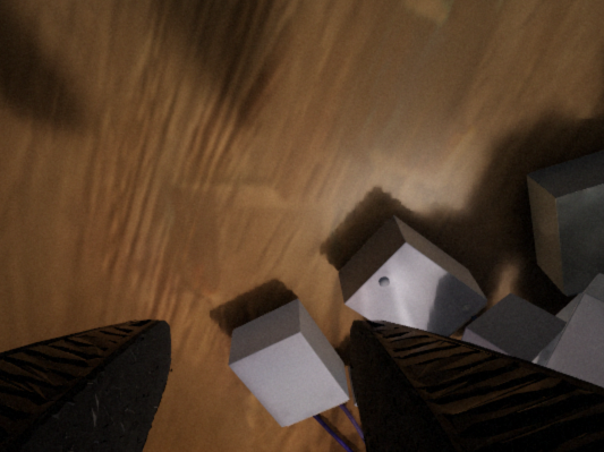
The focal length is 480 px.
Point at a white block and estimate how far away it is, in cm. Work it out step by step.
Position in the image: (272, 372)
Edges: (266, 409), (339, 357)
Span in the image = √((339 − 266)² + (409 − 357)²) = 90 px
Real span ≈ 2.9 cm
Depth = focal length × real span / span in the image = 480 × 2.9 / 90 = 15.5 cm
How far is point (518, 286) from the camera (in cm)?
15.0
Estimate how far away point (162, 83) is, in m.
0.120
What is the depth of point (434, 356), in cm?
6.7
